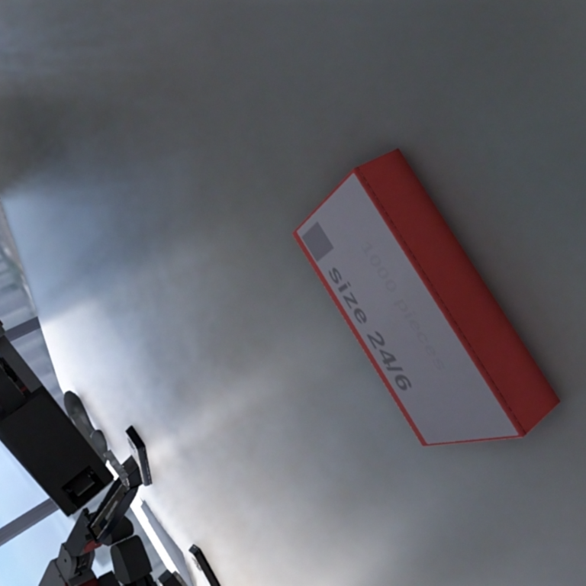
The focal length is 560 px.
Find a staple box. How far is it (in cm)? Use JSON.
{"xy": [481, 389], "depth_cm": 12.3}
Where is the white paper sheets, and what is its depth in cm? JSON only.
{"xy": [171, 547], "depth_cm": 82.3}
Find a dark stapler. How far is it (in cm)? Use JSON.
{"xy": [209, 577], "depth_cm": 63.0}
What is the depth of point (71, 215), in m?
0.423
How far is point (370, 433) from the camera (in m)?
0.203
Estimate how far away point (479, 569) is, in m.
0.184
